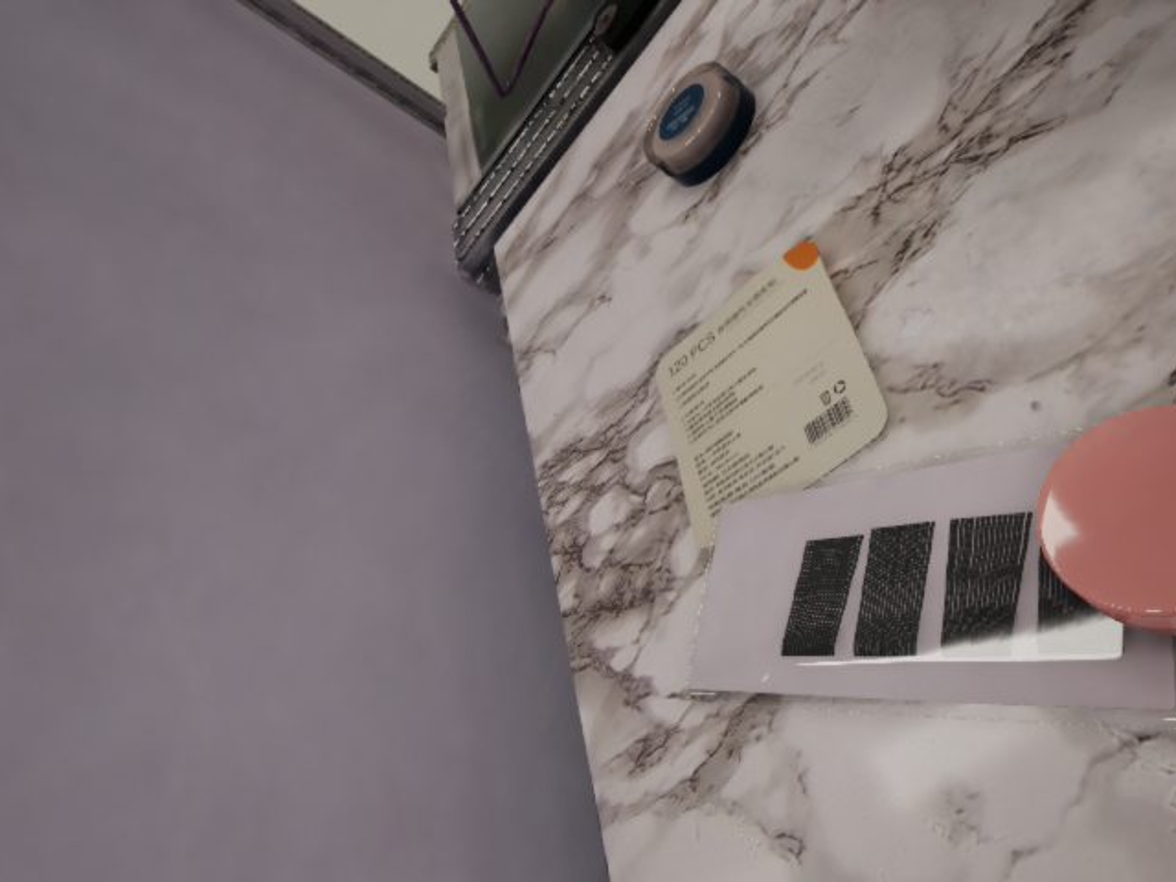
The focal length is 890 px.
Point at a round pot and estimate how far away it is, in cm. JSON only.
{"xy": [673, 144], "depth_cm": 48.6}
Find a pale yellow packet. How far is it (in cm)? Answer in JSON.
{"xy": [723, 399], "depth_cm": 39.5}
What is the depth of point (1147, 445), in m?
0.229
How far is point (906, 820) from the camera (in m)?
0.261
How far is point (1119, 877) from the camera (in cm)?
21.4
